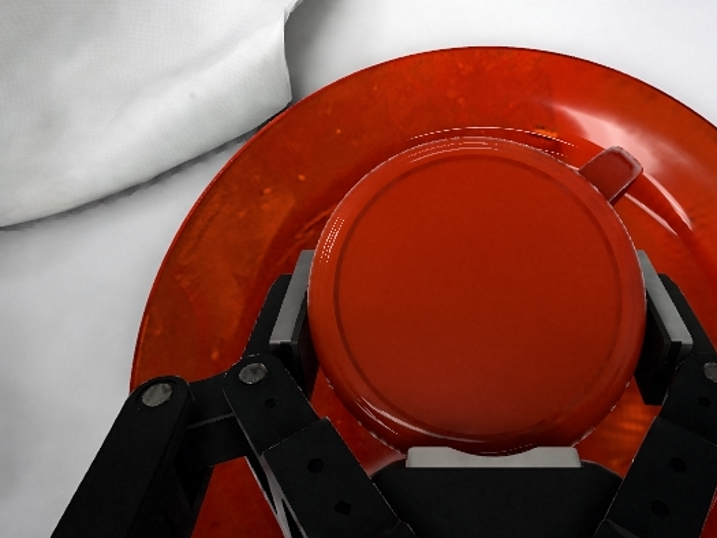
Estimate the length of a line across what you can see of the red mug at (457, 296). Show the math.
Physical size ≈ 7.7 cm
Edge pixels: (307, 296), (645, 296)
Apparent size = 645 - 307 = 338 px
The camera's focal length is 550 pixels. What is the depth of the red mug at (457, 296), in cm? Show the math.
Depth = focal length * physical size / apparent size = 550 * 7.7 / 338 = 12.5 cm
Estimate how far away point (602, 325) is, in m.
0.123
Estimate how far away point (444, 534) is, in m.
0.084
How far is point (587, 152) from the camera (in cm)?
23.3
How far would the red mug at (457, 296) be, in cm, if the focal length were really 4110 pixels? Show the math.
Depth = focal length * physical size / apparent size = 4110 * 7.7 / 338 = 93.6 cm
